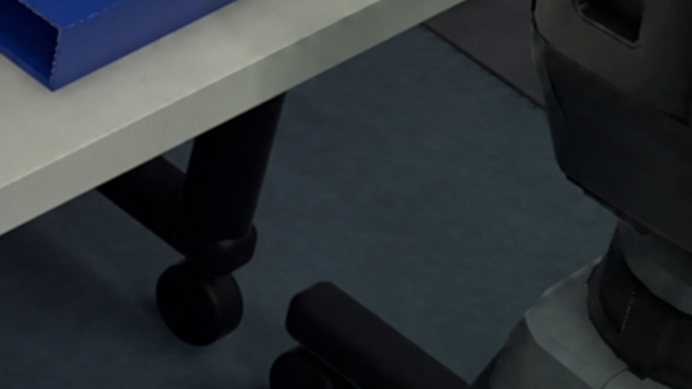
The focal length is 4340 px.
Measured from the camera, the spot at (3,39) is 1.6 metres away.
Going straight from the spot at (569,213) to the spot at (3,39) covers 1.4 metres.
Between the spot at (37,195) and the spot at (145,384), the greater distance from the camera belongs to the spot at (145,384).
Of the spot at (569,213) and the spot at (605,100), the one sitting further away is the spot at (569,213).
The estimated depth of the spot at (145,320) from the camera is 2.8 metres.
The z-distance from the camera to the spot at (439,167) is 2.9 metres.
